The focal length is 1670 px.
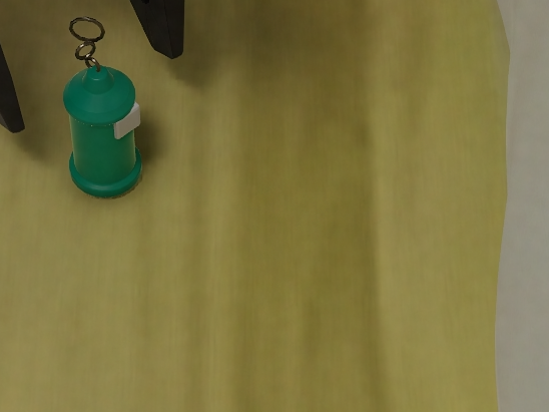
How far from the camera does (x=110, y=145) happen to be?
0.418 metres

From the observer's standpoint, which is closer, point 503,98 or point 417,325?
point 417,325

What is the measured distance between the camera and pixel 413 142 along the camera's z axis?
17.49 inches

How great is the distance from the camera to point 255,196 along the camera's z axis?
0.434m

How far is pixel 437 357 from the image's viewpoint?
0.406m

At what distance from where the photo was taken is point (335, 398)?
1.312 ft

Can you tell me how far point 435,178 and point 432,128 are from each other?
0.017 metres

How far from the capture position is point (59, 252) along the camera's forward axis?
1.392 feet

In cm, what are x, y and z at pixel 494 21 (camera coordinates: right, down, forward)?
(6.2, -5.2, 46.9)

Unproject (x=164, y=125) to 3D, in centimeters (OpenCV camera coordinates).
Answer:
(-2.9, -2.1, 44.8)

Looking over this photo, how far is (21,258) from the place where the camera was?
1.389ft

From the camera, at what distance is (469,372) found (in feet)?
1.325

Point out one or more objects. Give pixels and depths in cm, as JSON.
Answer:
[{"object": "green charm", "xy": [95, 105], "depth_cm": 40.7}]

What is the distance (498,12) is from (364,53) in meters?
0.041

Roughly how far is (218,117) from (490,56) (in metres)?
0.078

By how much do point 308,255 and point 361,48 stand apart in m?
0.070

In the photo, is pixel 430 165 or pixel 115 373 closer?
pixel 115 373
